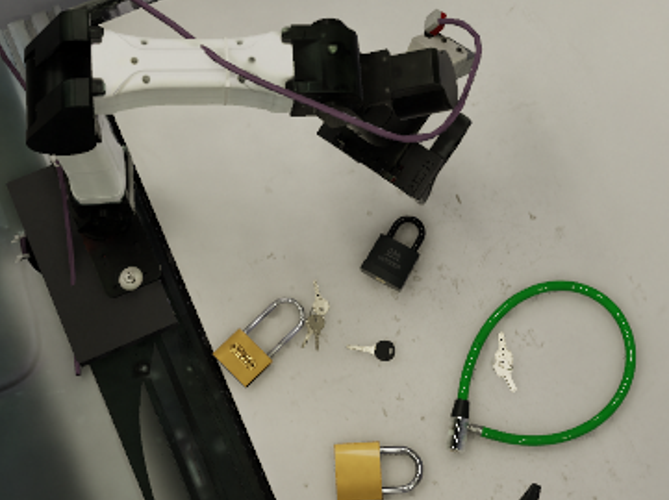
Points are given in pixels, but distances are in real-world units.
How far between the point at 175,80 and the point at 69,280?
1.598ft

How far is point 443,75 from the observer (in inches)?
49.15

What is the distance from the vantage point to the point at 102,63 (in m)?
1.174

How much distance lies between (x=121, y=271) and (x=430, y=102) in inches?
20.10

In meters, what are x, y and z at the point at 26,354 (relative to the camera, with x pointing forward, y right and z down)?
(1.594, -0.367, 0.125)

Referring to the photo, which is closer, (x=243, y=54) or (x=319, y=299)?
(x=243, y=54)

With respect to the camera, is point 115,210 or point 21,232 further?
point 21,232

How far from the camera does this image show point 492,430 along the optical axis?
1.531m

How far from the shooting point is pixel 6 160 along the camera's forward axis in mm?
1662

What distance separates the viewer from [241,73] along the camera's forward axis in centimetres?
118.1

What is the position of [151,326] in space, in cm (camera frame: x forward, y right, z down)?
(157.7, -21.7, 9.1)

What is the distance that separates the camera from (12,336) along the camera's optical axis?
1601 millimetres

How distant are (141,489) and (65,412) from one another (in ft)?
0.430

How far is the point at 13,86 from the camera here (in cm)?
168.8

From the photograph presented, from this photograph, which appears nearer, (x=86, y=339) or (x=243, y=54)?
(x=243, y=54)

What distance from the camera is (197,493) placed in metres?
1.542

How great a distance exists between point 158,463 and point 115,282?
0.222 meters
